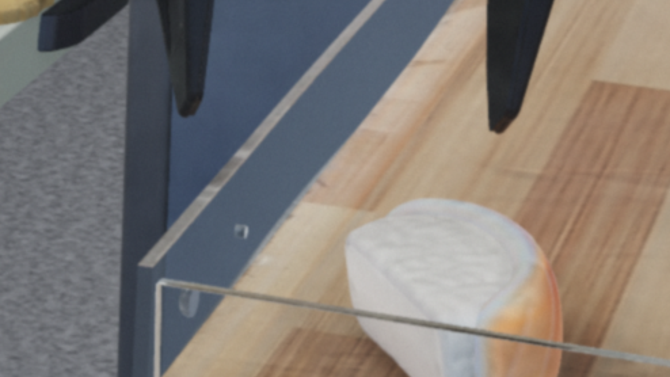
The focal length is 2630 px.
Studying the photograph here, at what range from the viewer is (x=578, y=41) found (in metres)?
0.727

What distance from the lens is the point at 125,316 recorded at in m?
0.993

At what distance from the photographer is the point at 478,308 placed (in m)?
0.488

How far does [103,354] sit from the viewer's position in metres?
1.947

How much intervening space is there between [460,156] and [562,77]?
7.2 cm

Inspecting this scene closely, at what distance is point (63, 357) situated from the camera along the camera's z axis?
1.938 metres

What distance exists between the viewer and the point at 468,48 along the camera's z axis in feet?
2.346

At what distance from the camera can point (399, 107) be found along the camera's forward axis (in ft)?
2.182

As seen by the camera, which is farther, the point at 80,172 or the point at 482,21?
the point at 80,172

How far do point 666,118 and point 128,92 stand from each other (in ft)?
1.097

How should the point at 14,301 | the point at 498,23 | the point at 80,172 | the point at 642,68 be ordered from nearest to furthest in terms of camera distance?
1. the point at 498,23
2. the point at 642,68
3. the point at 14,301
4. the point at 80,172

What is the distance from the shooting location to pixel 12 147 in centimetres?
234.7

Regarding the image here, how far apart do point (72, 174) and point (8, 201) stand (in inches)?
3.41

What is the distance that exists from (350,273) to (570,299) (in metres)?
0.055

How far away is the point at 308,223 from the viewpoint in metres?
0.588

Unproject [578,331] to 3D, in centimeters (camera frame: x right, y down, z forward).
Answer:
(5.0, 2.9, 54.0)

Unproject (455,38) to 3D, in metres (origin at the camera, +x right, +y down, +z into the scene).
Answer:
(0.033, -0.041, 0.722)

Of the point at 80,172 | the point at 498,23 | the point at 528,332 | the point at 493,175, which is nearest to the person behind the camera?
the point at 528,332

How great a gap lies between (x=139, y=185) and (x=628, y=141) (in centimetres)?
35.3

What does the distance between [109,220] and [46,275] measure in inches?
5.18

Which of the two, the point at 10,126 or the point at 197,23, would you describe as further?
the point at 10,126

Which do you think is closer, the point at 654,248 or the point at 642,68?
the point at 654,248

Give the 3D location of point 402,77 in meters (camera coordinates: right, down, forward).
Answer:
(0.018, -0.029, 0.688)
